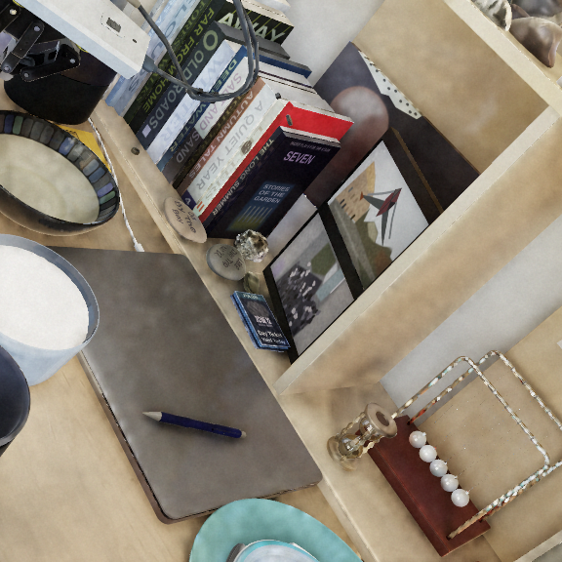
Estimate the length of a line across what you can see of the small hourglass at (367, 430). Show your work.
Physical size: about 8.8 cm
Edges: (333, 460), (389, 413)
Size in pixels = sqrt((389 - 333)^2 + (460 - 413)^2) = 73 px
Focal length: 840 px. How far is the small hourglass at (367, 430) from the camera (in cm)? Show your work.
Distance = focal length * physical size / size in pixels = 840 * 8.8 / 73 = 101.3 cm
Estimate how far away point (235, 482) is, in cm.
88.6
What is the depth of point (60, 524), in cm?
74.5
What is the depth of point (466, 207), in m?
0.88
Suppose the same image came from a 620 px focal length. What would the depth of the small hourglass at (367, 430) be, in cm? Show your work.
Distance = focal length * physical size / size in pixels = 620 * 8.8 / 73 = 74.7 cm
